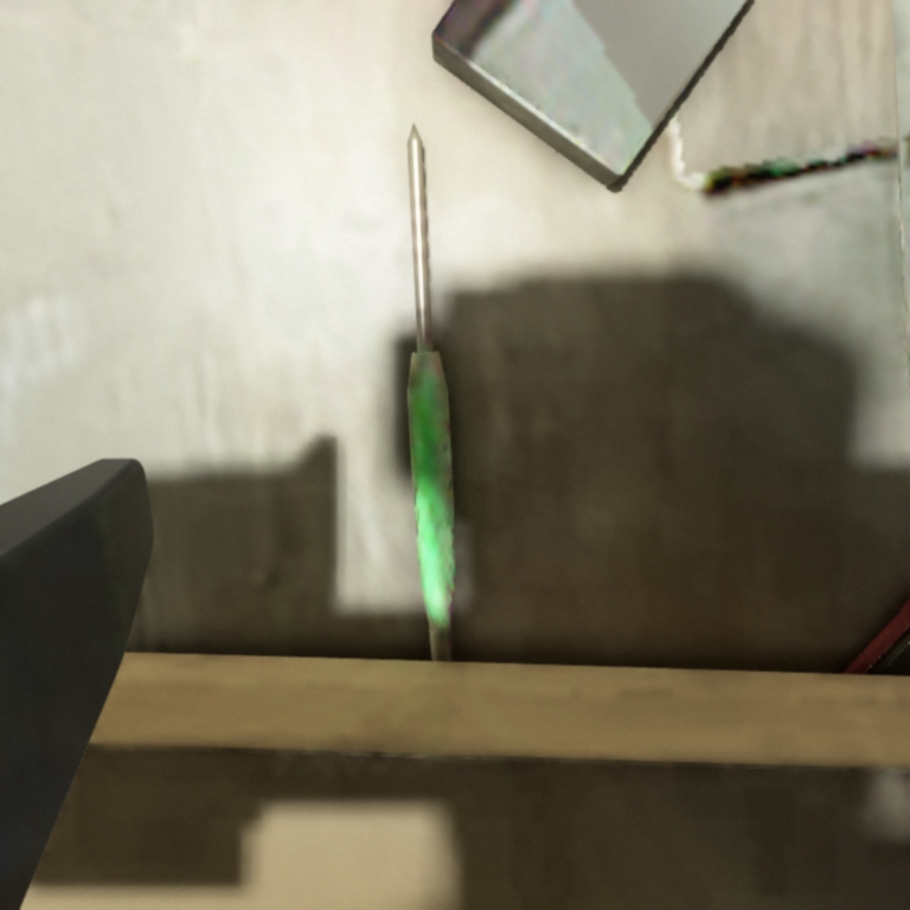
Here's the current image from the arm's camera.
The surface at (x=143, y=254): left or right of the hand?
Left, I think.
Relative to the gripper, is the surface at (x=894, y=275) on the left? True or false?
False.
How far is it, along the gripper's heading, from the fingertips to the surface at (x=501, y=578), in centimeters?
8.3 centimeters in the pointing direction.
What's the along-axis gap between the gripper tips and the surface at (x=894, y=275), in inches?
Around 4.1 inches forward.
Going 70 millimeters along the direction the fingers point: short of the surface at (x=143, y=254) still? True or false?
True.
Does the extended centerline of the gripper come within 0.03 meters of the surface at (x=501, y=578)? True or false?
False.
